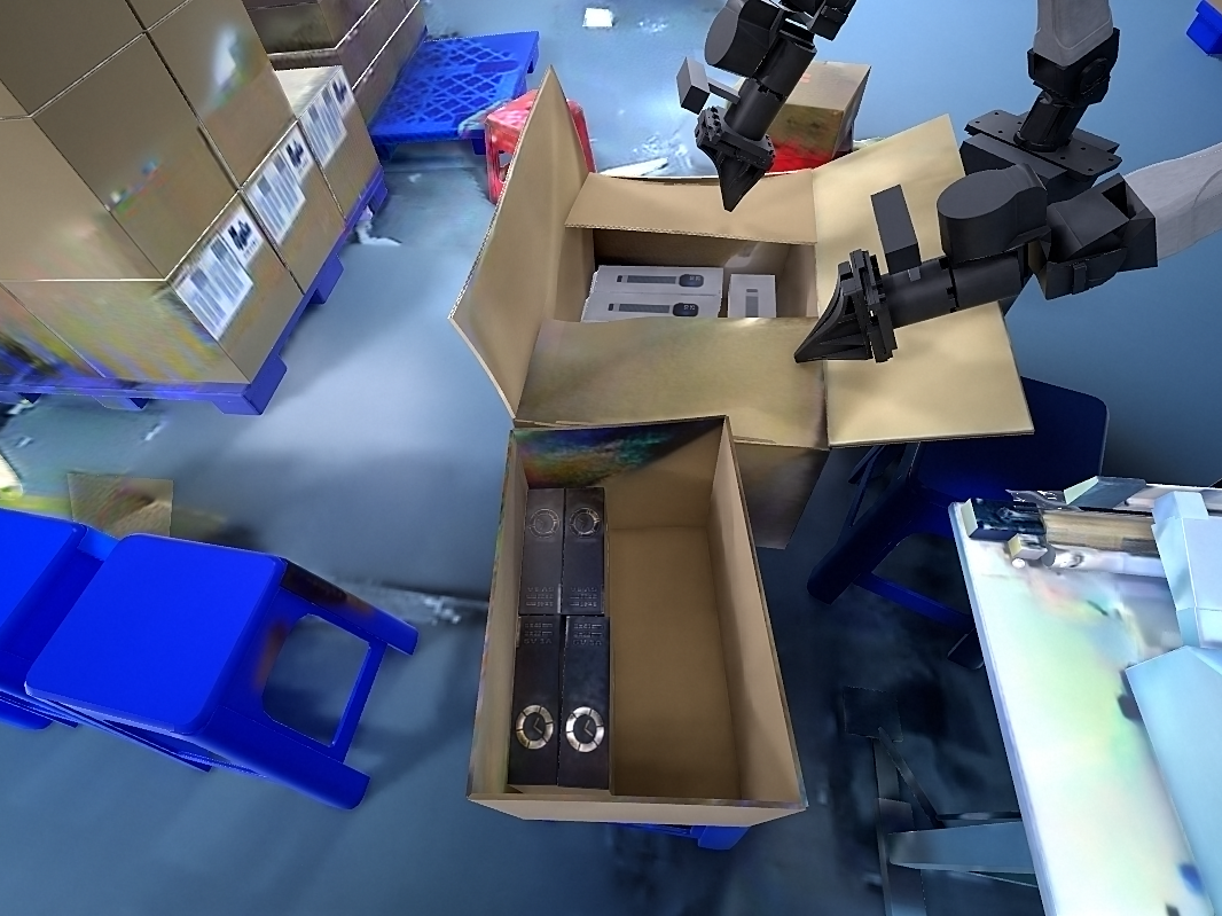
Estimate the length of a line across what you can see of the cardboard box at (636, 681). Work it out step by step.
Actual size ≈ 35.4 cm
Edges: (636, 422), (636, 823)
Size in the image = 823 - 422 = 401 px
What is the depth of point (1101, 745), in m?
0.415
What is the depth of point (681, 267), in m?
1.067
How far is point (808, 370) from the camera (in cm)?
66.1
